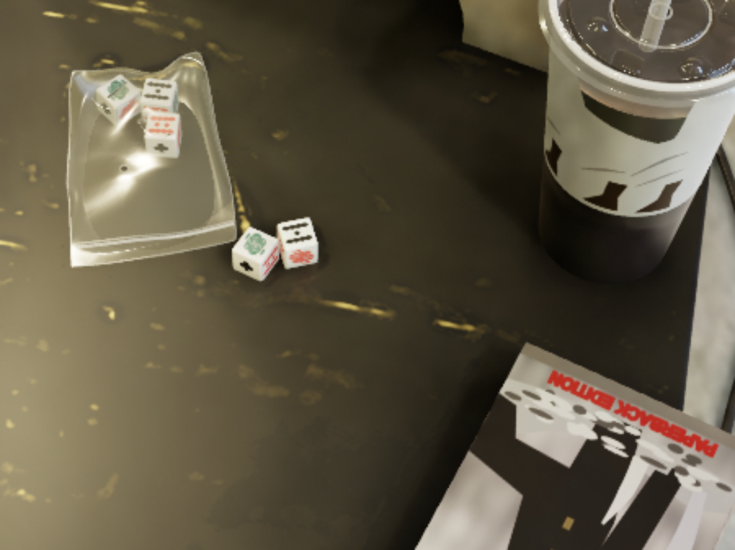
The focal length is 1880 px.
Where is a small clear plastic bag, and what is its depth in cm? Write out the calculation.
Pixel: (195, 195)
Opposite edges: (67, 171), (222, 147)
Apparent span = √((222 - 67)² + (171 - 147)²) = 157 px
Physical span ≈ 7.5 cm
Distance from the camera = focal length × physical span / apparent span = 1880 × 7.5 / 157 = 89.8 cm
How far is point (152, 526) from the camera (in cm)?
79.7
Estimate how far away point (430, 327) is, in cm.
84.4
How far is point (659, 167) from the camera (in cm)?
76.4
